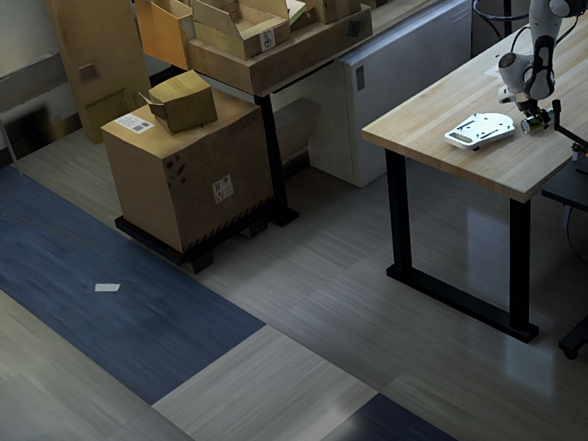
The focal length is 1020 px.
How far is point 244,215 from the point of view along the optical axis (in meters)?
4.58

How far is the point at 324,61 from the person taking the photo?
14.738 feet

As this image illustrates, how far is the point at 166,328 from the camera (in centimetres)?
422.0

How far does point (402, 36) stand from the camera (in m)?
4.72

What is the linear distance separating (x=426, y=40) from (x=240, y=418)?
6.869ft

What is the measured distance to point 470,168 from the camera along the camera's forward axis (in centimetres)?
359.0

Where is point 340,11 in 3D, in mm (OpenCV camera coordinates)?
(201, -904, 4429)

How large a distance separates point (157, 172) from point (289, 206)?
2.782 feet

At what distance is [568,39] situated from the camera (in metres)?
4.32

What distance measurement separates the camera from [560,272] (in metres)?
4.22

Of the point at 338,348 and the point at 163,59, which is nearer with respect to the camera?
the point at 338,348

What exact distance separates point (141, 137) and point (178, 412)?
1190 millimetres

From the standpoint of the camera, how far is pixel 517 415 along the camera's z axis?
3.60 m

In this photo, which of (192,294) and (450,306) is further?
(192,294)

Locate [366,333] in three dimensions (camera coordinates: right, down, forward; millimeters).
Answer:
(287, 448, 4051)

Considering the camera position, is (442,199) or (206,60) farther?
(442,199)

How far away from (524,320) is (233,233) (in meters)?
1.36
